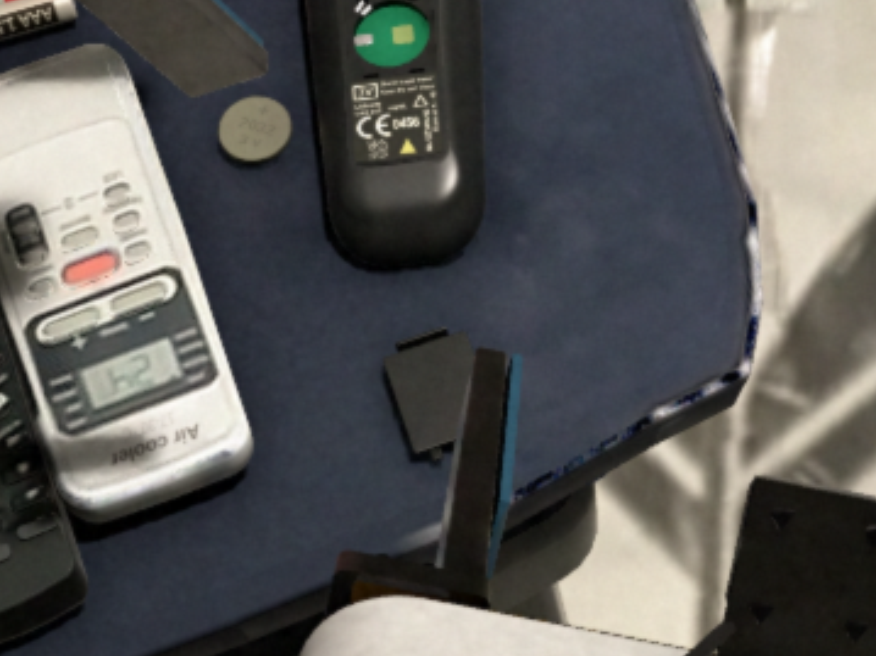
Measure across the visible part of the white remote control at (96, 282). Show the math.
Real span ≈ 5.2 cm
Edge pixels: (0, 315), (192, 251)
Span in pixels = √((192 - 0)² + (315 - 251)²) = 202 px
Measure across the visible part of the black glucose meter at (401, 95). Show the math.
Real span ≈ 4.4 cm
Edge pixels: (317, 101), (482, 91)
Span in pixels = √((482 - 317)² + (101 - 91)²) = 165 px
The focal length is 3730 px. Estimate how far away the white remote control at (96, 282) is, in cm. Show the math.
Depth = focal length · real span / span in pixels = 3730 · 5.2 / 202 = 96.0 cm
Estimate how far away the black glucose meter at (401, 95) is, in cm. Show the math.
Depth = focal length · real span / span in pixels = 3730 · 4.4 / 165 = 99.5 cm
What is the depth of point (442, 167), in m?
0.973
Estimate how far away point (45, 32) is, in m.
1.024
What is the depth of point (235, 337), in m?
0.976
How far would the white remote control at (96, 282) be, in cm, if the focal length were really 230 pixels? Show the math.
Depth = focal length · real span / span in pixels = 230 · 5.2 / 202 = 5.9 cm
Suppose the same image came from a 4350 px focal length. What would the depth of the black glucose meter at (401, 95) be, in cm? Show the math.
Depth = focal length · real span / span in pixels = 4350 · 4.4 / 165 = 116.0 cm
